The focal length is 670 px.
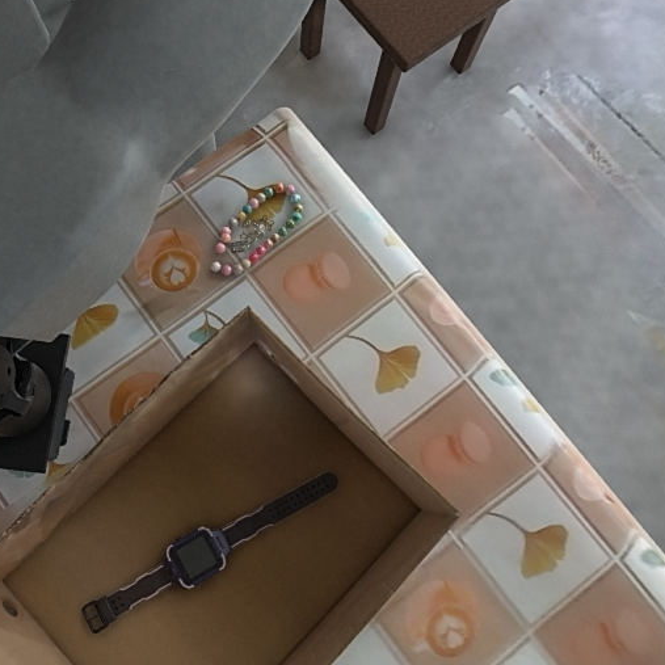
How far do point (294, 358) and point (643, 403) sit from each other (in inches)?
33.95

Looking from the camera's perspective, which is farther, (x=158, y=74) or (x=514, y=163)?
(x=514, y=163)

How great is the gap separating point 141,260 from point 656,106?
1.091 metres

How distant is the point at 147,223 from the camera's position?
1.295ft

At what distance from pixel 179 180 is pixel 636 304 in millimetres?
880

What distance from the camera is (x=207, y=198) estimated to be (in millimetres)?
659

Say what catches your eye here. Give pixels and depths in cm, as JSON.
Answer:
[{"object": "purple smartwatch", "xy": [209, 550], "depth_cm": 56.8}, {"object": "brown cardboard box", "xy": [293, 584], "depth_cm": 58.3}]

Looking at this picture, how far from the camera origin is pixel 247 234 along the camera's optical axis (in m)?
0.653

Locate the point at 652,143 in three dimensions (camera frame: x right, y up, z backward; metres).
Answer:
(0.591, 0.350, -1.283)

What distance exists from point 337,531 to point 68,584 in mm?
237

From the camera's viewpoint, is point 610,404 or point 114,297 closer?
point 114,297

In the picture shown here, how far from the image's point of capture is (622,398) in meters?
1.166

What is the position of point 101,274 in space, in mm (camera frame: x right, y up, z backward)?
(-132, 33, -377)

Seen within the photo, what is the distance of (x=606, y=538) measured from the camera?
0.615 metres

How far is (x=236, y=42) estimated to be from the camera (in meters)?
0.350

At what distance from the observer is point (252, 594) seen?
0.578 m

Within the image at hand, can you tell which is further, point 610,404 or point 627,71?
point 627,71

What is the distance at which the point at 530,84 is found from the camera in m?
1.289
